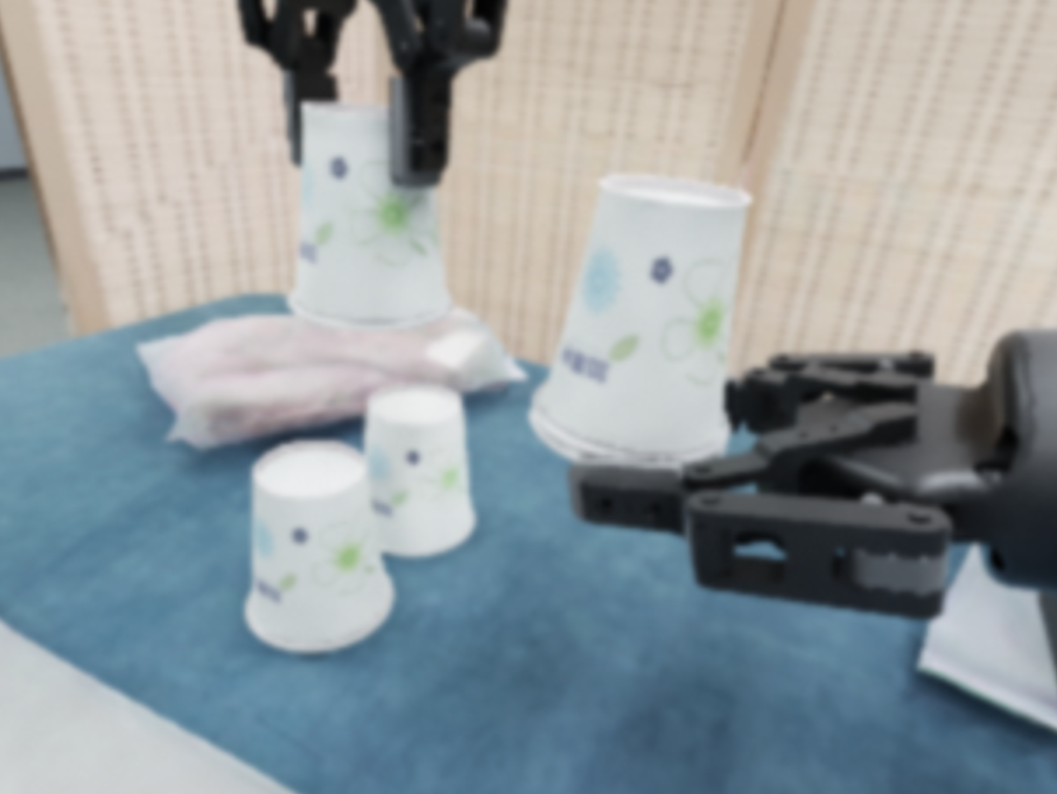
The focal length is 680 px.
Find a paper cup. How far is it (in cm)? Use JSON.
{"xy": [306, 554], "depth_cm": 30.2}
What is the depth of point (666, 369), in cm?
21.2
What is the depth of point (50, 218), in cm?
62.9
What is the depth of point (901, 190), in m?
0.744
